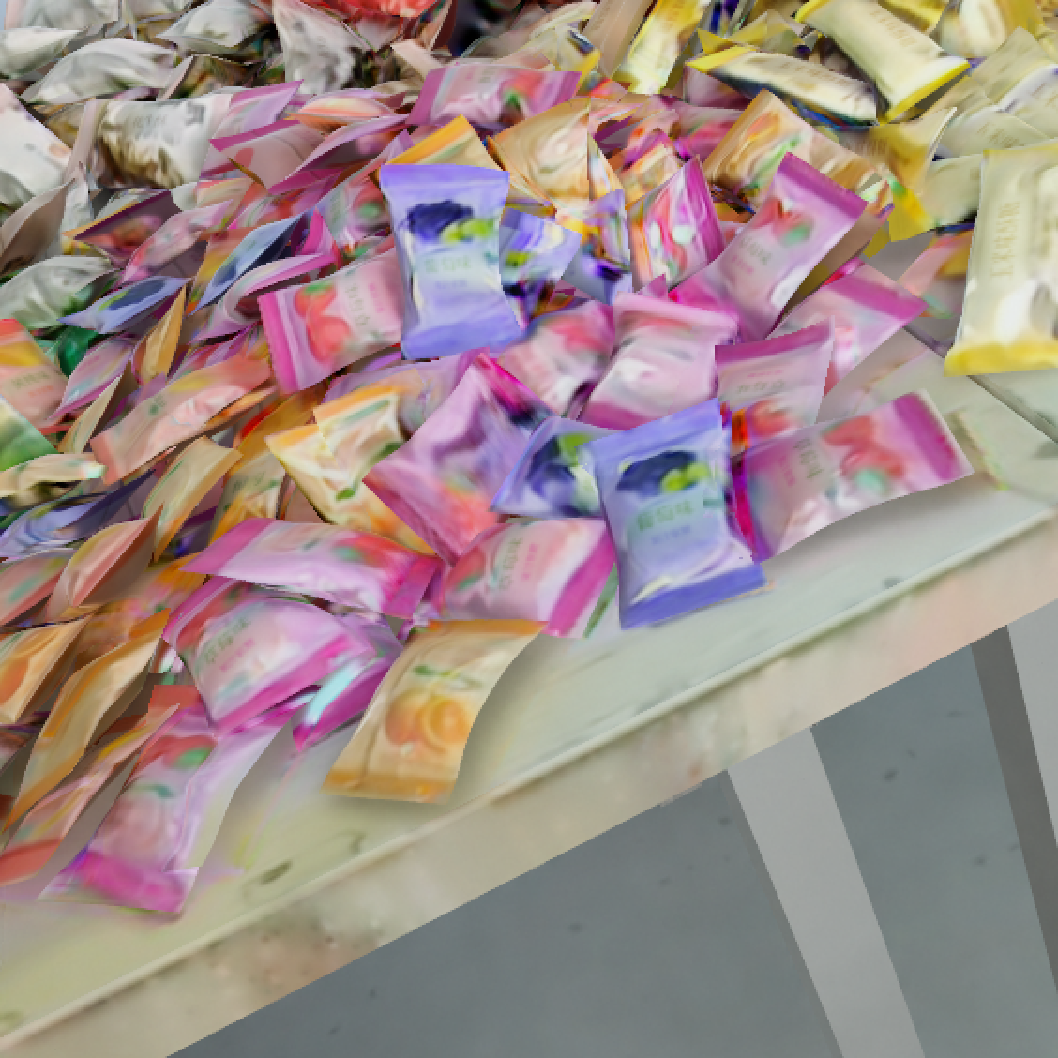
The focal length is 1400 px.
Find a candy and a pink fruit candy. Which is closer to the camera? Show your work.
Candy: pixel (4, 683), depth ≈ 36.1 cm
Pink fruit candy: pixel (809, 214), depth ≈ 40.2 cm
Depths: 36.1 < 40.2
Answer: candy
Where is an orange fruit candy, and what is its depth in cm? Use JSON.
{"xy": [409, 710], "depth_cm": 31.4}
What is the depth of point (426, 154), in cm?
44.6
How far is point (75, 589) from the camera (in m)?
0.368
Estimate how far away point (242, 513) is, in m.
0.388
